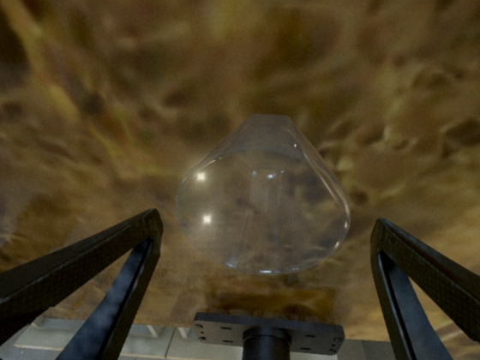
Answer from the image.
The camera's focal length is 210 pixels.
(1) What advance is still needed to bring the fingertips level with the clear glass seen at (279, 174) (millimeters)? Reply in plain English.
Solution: Roughly 74 millimetres ahead of the tips.
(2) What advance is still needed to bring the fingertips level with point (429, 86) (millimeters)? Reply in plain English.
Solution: Roughly 89 millimetres ahead of the tips.
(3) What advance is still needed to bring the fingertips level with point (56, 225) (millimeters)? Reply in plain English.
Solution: Roughly 91 millimetres ahead of the tips.
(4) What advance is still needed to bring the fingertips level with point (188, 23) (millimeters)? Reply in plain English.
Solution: Roughly 89 millimetres ahead of the tips.
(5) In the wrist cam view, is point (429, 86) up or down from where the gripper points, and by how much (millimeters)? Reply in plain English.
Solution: Point (429, 86) is 45 millimetres up.
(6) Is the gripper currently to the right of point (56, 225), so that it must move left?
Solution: yes
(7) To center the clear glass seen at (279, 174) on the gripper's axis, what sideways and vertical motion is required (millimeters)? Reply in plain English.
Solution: In the end effector's frame, pointing the fingers straight at the clear glass seen at (279, 174) calls for a shift of 9 millimetres to the right and 20 millimetres down.
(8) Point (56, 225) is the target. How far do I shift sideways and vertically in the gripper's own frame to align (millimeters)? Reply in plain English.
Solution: The in-plane displacement from the gripper axis to point (56, 225) amounts to 242 millimetres to the left and 112 millimetres down.
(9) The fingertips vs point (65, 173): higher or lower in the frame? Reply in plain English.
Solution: In the frame, the fingertips appear lower than point (65, 173).
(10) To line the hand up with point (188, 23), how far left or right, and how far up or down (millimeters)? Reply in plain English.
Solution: Roughly 52 millimetres to the left and 80 millimetres up.
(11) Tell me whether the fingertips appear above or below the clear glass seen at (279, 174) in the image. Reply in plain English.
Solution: The fingertips appear below the clear glass seen at (279, 174) in the image.
